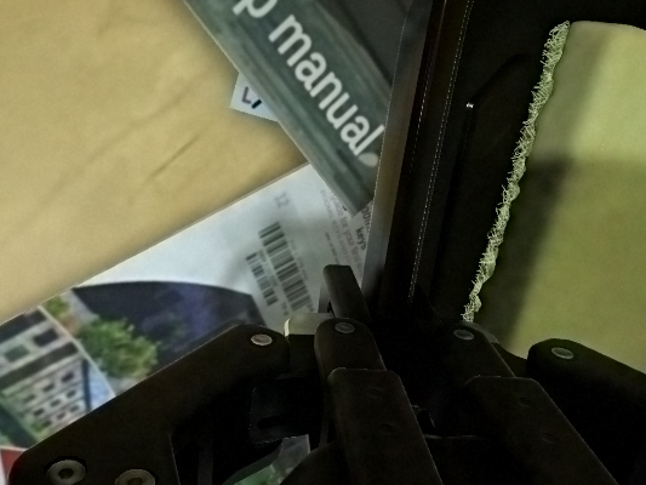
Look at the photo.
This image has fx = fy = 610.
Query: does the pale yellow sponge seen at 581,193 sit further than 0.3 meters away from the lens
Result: nope
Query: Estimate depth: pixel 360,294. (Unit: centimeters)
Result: 15.0 centimeters
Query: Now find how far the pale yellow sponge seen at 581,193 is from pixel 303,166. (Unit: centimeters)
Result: 11.1 centimeters
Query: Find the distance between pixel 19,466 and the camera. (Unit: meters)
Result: 0.078 meters
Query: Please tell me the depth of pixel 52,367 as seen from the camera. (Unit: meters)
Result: 0.231 meters
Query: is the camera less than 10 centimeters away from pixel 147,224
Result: nope
